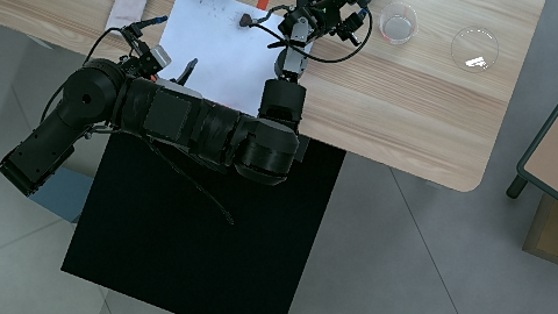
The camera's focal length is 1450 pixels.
Can you tell me whether point column 523, row 71 or point column 229, row 279 is closer to the camera?
(A) point column 523, row 71
(B) point column 229, row 279
(B) point column 229, row 279
distance camera the empty clear petri dish seen at column 472, row 55
(A) 1.93 m
(B) 2.93 m
(B) 2.93 m
Depth to the clear plastic beaker seen at column 394, row 30, please.
(A) 1.54 m
(B) 2.94 m
(B) 2.94 m
What distance separates point column 394, row 155 from the camera?
(A) 6.16 m
(B) 2.93 m
(C) 12.97 m
(B) 2.93 m
